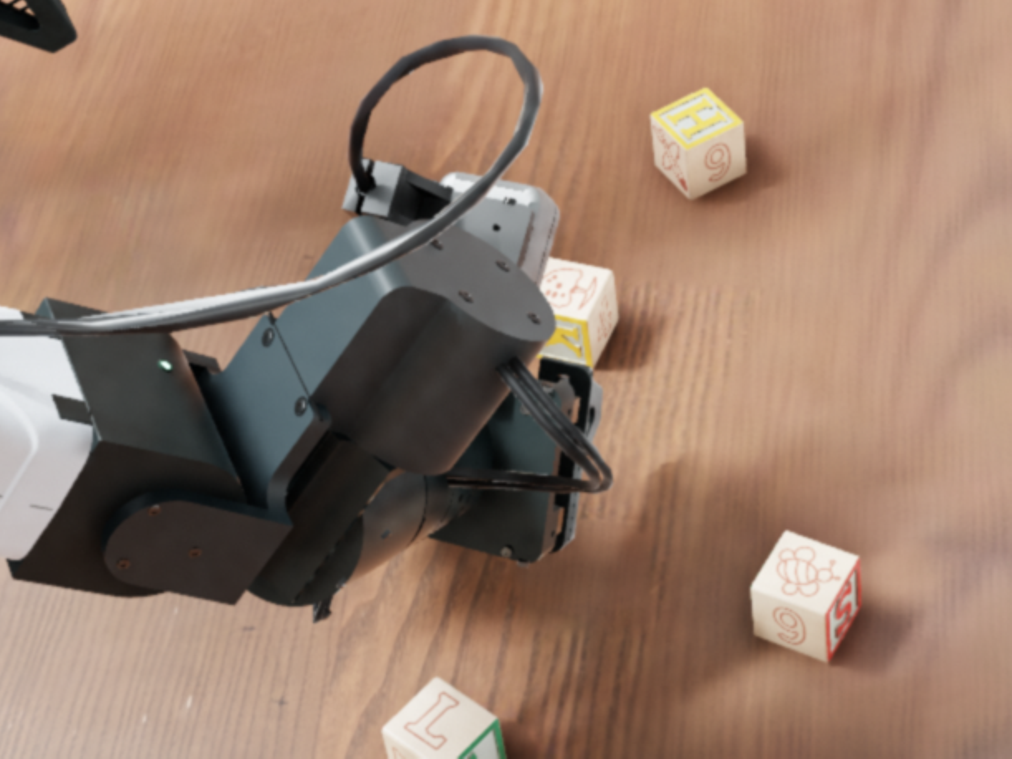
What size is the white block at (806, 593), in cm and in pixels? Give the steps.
Physical span ≈ 4.0 cm
Opposite edges: (786, 647), (825, 545)
Span in the image = √((825 − 786)² + (647 − 545)²) = 109 px
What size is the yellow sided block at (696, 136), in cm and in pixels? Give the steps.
Physical span ≈ 4.1 cm
Opposite edges: (679, 100), (720, 185)
Span in the image = √((720 − 679)² + (185 − 100)²) = 94 px
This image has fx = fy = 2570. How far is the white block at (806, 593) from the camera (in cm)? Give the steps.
Distance = focal length × physical span ÷ span in the image = 2570 × 4.0 ÷ 109 = 94.3 cm
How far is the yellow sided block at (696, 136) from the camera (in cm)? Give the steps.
Distance = focal length × physical span ÷ span in the image = 2570 × 4.1 ÷ 94 = 112.1 cm
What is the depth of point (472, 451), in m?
0.886
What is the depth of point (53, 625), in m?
0.994
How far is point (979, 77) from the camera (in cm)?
114.4
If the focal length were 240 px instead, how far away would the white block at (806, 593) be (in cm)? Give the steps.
Distance = focal length × physical span ÷ span in the image = 240 × 4.0 ÷ 109 = 8.8 cm
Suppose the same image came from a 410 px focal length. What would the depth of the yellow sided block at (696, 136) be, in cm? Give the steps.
Distance = focal length × physical span ÷ span in the image = 410 × 4.1 ÷ 94 = 17.9 cm
